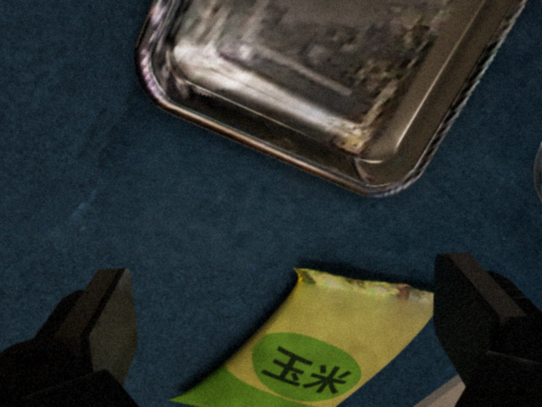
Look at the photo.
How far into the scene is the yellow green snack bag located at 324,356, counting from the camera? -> It's 45.0 centimeters away.
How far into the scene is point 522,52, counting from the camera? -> It's 39.0 centimeters away.
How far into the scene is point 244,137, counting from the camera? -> It's 38.2 centimeters away.
